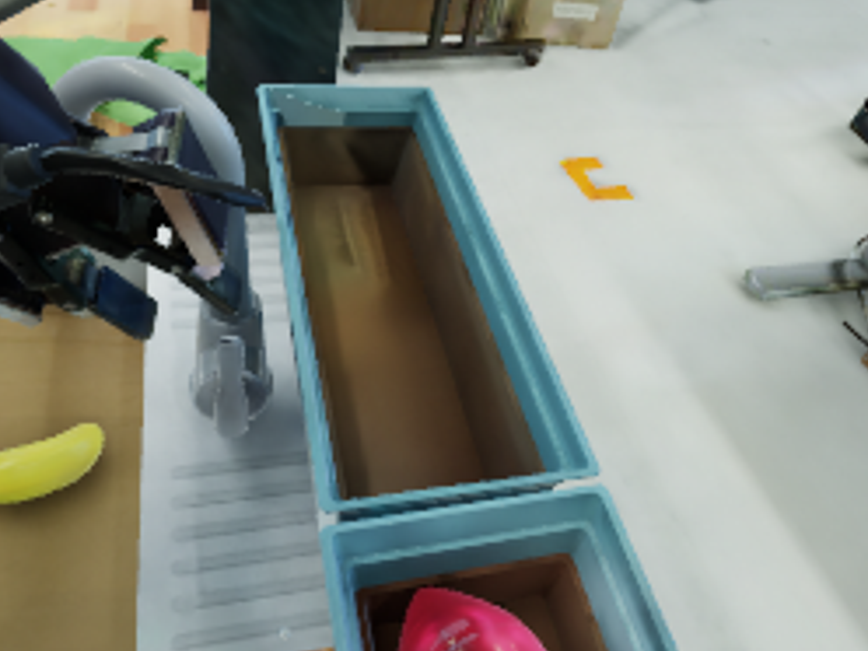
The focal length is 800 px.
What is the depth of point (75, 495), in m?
0.522
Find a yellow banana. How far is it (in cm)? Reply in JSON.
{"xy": [57, 460], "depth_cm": 50.5}
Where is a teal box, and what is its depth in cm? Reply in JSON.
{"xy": [369, 169], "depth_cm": 48.7}
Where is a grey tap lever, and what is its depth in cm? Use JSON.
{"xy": [215, 400], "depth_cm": 42.0}
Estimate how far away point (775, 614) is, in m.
1.033
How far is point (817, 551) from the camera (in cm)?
111.2
